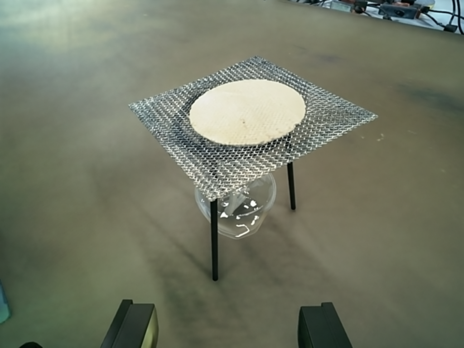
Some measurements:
How far do the fingertips need to slide left or right to match up with the wire gauze at pixel (240, 118)?
8 millimeters right
Estimate the left/right move needed to align the gripper with the black tripod at pixel (215, 267).
12 millimeters left
how much further does the gripper need to advance to be level with the black tripod at pixel (215, 267)
A. 34 millimeters
B. 74 millimeters
B. 74 millimeters
In order to align with point (167, 132), should the arm translate left or right?
A. left
B. right
A. left
Should the jaws be shifted right to match up with point (369, 154)?
A. No
B. Yes
B. Yes
how far forward along the tool axis is the wire gauze at pixel (240, 118) relative to the finger tips
A. 195 millimeters
B. 120 millimeters
C. 318 millimeters
D. 74 millimeters
D. 74 millimeters
